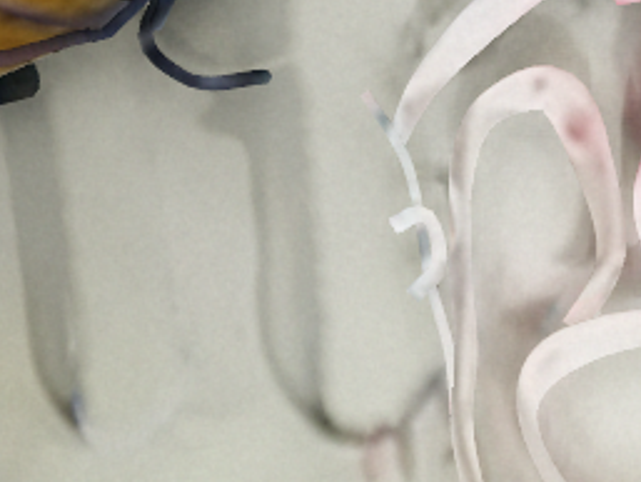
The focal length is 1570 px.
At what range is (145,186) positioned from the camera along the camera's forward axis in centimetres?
24.0

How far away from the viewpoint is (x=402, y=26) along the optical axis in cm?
22.9

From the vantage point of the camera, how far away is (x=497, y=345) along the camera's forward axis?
21.9 cm

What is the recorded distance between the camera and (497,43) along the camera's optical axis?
223 millimetres

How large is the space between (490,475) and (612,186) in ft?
0.140

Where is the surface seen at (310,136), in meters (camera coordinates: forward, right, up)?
(0.232, -0.001, 0.015)

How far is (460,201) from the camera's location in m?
0.219

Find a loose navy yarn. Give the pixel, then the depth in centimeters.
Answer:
(163, 3), 23.6 centimeters

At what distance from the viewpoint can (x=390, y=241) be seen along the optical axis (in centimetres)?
22.6

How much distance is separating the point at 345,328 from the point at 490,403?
24mm

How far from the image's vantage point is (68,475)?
23.9cm

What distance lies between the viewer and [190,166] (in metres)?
0.238

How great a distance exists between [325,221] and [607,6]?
0.050 meters

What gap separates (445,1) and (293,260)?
0.143 ft

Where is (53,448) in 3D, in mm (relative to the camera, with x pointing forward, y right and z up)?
(241, -41, -32)
